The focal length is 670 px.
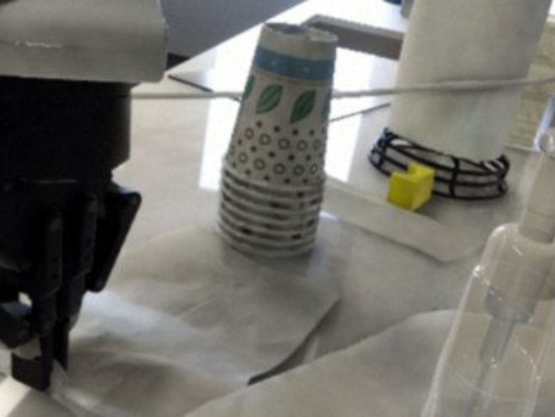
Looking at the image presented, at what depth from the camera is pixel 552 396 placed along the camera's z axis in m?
0.426

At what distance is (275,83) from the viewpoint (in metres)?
0.495

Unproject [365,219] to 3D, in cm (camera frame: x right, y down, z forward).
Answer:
(8.4, 1.1, 63.4)

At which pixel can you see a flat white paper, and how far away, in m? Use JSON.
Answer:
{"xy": [345, 195], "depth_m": 0.666}

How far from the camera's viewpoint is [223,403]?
0.337 meters

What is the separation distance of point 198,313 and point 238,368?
6.4cm

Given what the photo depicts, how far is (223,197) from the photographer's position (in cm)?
54.8

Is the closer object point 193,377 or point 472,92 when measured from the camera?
point 193,377

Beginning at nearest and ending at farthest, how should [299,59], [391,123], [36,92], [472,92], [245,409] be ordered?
[36,92] < [245,409] < [299,59] < [472,92] < [391,123]

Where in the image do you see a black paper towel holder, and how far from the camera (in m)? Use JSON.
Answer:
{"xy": [382, 152], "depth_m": 0.770}

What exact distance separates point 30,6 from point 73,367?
0.733 ft

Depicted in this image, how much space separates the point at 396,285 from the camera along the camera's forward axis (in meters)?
0.532

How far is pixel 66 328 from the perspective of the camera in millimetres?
347

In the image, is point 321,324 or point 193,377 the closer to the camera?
point 193,377

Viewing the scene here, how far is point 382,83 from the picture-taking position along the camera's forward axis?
1246 mm

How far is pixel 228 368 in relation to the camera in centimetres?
38.8

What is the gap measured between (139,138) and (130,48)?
0.537m

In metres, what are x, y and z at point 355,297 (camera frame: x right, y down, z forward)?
(0.059, 0.068, 0.504)

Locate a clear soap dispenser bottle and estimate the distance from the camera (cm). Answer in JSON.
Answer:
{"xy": [469, 383], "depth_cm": 31.4}

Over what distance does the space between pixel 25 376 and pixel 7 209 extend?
110mm
